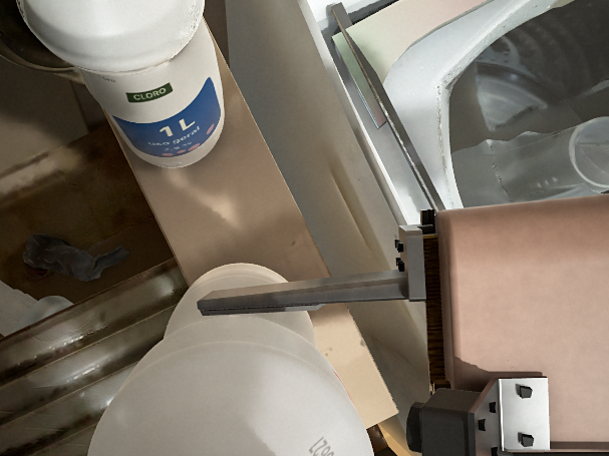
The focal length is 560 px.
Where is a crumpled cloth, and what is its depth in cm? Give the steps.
Location: (80, 261)
Edges: (25, 251), (113, 265)
Span in the image = sqrt((113 - 25)**2 + (265 - 251)**2) = 89 px
Physical span ~ 12.8 cm
Depth = focal length * physical span / span in the image = 560 * 12.8 / 89 = 80.5 cm
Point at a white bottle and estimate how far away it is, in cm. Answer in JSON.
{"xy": [144, 41], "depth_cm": 21.5}
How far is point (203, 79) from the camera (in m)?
0.299
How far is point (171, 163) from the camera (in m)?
0.390
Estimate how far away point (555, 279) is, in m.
0.197
